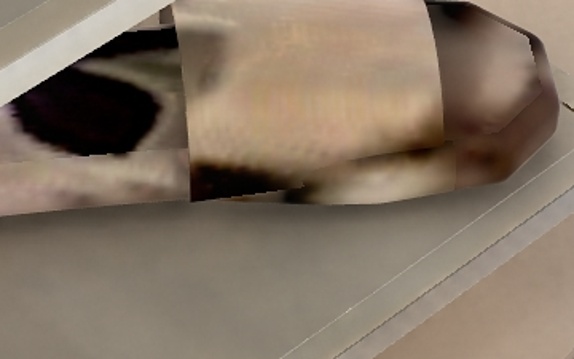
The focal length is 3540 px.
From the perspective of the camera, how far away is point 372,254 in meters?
1.424

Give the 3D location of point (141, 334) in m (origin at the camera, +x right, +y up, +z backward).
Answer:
(-0.057, -0.061, -1.390)

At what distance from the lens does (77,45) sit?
1.145 metres

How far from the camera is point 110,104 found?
1442mm

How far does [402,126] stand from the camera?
142.6cm

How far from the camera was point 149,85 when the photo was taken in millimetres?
1451

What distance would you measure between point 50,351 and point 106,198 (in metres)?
0.077

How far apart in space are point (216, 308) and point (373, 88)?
110 mm

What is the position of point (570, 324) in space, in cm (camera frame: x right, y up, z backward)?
(12.0, -6.1, -149.4)

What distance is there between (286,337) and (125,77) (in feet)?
0.455

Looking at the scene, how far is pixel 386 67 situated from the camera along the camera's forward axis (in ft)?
4.683

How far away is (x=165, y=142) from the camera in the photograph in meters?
1.427

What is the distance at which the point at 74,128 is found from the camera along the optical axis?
1431mm

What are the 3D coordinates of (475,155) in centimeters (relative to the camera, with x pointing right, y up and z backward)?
(7.6, 1.0, -143.4)

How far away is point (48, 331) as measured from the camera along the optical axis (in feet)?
4.562

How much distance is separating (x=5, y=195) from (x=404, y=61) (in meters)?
0.169

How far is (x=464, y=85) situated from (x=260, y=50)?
9.2cm

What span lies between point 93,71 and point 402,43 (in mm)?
129
